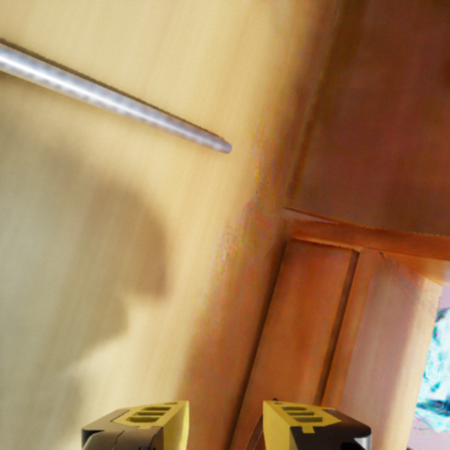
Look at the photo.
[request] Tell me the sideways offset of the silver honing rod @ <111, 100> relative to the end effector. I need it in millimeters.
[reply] Around 54 millimeters left.
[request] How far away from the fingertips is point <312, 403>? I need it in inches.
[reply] Around 3.5 inches to point <312, 403>.
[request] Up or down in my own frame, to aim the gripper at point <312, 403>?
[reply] Shift down.
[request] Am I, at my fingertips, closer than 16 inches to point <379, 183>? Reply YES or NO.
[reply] YES
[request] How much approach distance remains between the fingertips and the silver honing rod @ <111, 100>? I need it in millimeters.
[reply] It's 12 millimeters.
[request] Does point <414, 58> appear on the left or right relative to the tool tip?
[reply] Confirmed: right.
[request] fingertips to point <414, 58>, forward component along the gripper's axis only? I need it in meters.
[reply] About 0.129 meters.
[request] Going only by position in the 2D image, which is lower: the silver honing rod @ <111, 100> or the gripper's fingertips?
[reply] The gripper's fingertips are lower in the 2D image.
